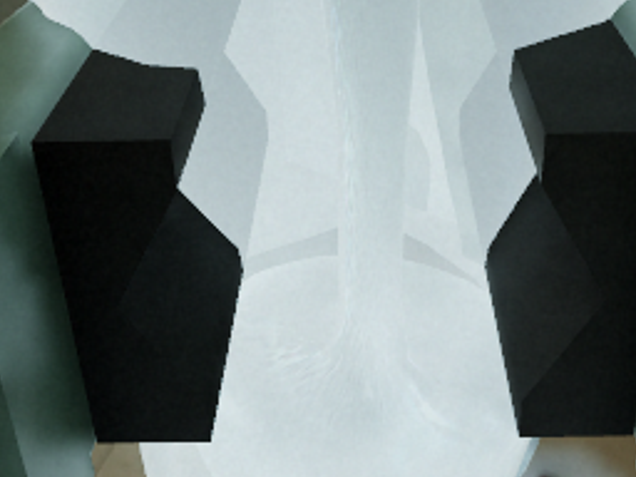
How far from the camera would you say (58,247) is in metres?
0.059

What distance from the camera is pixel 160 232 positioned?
71 mm

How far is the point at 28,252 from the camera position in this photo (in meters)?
0.054

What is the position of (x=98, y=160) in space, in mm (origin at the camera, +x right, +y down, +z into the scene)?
(-12, -4, 56)

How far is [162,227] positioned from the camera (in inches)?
2.81

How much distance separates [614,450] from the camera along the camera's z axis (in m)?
0.153

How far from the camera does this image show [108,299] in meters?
0.060

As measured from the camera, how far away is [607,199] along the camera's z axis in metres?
0.056

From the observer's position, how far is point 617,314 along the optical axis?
0.059 m

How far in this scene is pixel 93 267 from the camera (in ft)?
0.195
